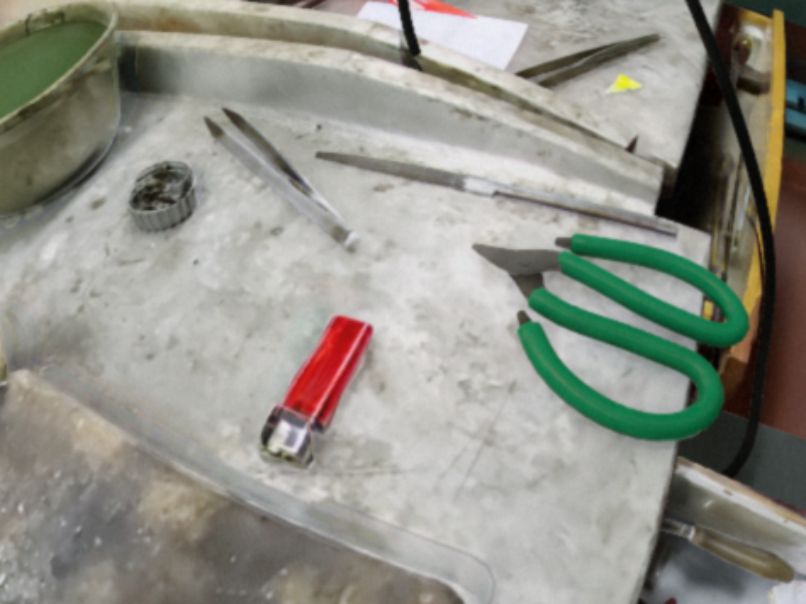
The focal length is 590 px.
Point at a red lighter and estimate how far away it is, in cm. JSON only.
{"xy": [328, 362], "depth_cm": 25.1}
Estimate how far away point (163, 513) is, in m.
0.191
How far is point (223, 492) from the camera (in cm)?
19.5
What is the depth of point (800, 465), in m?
0.763
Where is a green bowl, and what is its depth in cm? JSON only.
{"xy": [19, 134], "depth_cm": 30.0}
